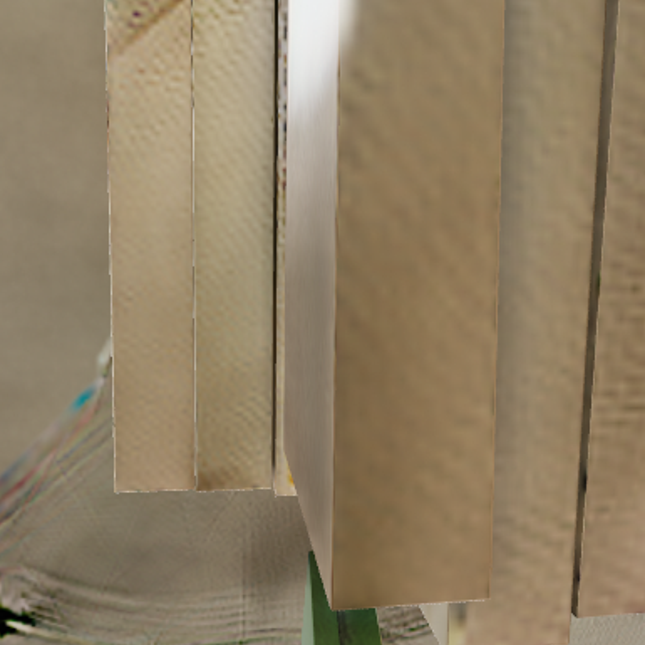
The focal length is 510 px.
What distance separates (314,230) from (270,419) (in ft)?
0.337

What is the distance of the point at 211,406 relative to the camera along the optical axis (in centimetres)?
18.6

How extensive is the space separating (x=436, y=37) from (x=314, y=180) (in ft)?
0.115

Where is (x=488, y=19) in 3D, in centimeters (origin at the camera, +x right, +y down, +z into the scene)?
(2.8, -5.1, 8.5)

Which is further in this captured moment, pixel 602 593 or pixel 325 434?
pixel 602 593

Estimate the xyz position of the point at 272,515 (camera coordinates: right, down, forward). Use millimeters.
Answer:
(-39, 145, 386)

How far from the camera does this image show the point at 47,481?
35.5 centimetres

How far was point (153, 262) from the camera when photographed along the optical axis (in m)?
0.176

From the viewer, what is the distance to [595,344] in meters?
0.109

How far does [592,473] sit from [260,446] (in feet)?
0.374

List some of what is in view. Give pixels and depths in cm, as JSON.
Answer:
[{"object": "wooden plank", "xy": [406, 525], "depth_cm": 8.8}]

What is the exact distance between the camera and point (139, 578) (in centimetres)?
37.4

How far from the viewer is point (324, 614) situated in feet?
0.292

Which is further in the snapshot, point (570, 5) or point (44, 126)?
point (44, 126)

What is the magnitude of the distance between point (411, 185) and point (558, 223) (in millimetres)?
40

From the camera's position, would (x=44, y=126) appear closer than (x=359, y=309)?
No

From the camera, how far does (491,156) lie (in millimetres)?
87

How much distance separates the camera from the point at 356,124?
0.271 feet
